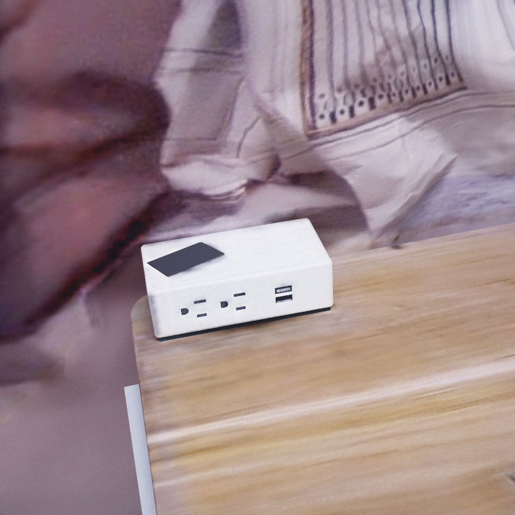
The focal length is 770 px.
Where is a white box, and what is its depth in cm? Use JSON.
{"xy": [256, 285], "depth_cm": 57.8}
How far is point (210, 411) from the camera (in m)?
0.524
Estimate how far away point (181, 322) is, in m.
0.581
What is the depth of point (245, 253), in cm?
59.8
